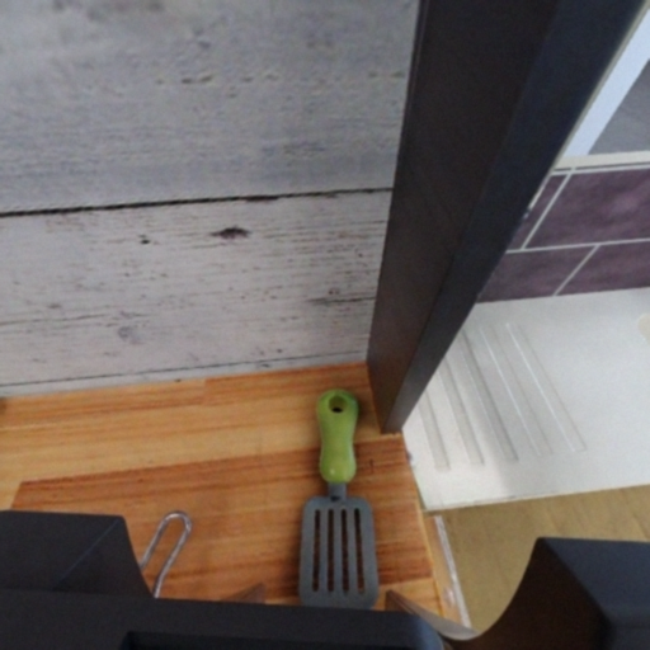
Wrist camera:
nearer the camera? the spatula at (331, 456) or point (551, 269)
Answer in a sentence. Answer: For the spatula at (331, 456) versus point (551, 269), closer to the camera is the spatula at (331, 456).
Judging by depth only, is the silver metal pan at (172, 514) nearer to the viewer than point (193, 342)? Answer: yep
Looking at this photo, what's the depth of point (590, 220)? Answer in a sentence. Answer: Point (590, 220) lies at roughly 6.9 inches from the camera.
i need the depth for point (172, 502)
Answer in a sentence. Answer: Relative to the camera, point (172, 502) sits at a depth of 6.3 inches.
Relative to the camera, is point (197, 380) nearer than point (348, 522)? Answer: nope
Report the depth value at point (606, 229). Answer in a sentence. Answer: Looking through the camera, point (606, 229) is about 7.1 inches away.
